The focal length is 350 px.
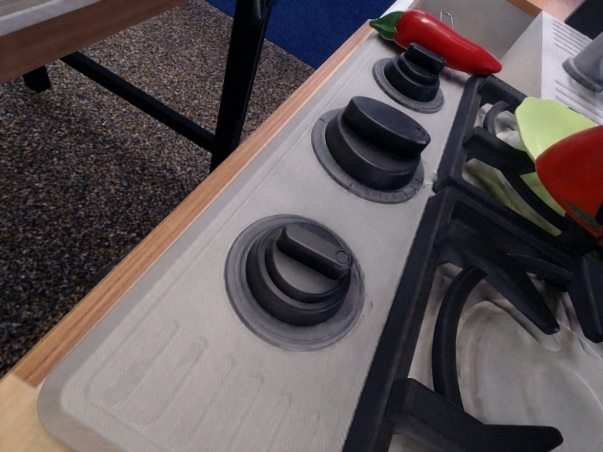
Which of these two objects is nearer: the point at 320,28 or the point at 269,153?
the point at 269,153

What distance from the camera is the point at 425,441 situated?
91mm

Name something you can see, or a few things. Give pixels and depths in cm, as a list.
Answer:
- red pepper (443, 37): 22.0 cm
- stove knob (366, 152): 14.8 cm

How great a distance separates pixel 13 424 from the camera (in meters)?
0.086

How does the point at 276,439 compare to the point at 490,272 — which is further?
the point at 490,272

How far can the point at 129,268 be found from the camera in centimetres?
11.5

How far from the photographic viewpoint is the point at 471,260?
0.129m

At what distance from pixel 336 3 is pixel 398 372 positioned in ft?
3.608

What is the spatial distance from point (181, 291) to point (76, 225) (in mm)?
669

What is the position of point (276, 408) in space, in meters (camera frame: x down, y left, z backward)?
(0.050, 0.007, -0.095)

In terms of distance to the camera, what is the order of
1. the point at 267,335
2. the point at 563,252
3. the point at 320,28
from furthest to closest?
the point at 320,28 → the point at 563,252 → the point at 267,335

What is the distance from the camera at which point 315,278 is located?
0.339ft

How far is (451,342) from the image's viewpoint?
10.8 cm

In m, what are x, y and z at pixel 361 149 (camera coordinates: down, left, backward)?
(-0.032, -0.026, -0.147)

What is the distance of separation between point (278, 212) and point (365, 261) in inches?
1.49

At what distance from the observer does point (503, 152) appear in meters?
0.173

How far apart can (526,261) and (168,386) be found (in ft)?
0.455

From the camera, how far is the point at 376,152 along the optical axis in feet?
0.491
